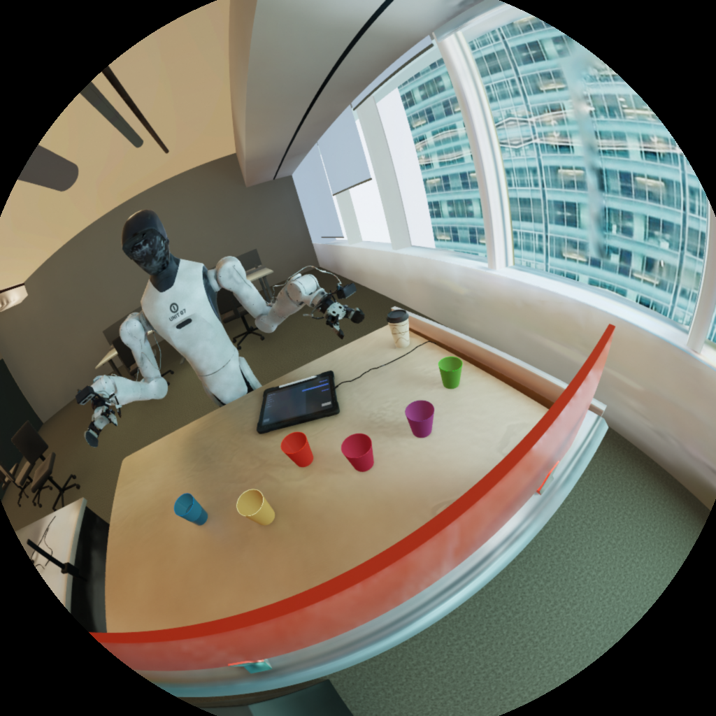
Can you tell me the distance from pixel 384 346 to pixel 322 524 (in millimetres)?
785

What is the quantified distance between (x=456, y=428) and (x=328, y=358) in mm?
671

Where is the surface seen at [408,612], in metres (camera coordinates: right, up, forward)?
(0.089, -0.446, 0.305)

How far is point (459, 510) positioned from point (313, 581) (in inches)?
18.93

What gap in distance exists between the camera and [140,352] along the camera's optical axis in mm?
841

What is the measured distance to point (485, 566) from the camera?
1.114ft

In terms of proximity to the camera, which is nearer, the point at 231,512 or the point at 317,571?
the point at 317,571

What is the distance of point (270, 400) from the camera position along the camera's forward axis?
1.002 metres

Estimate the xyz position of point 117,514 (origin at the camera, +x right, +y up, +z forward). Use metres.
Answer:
(-0.951, -0.620, 0.601)

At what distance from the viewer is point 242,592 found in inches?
15.94

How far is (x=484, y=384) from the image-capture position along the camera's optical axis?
2.647 feet

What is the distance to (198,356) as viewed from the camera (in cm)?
96.0

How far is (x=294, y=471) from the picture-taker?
706mm

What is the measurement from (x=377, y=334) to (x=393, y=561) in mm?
1147

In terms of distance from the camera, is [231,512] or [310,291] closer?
[231,512]

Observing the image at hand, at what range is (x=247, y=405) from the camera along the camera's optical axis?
103.1cm

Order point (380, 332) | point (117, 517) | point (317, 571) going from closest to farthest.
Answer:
1. point (317, 571)
2. point (117, 517)
3. point (380, 332)
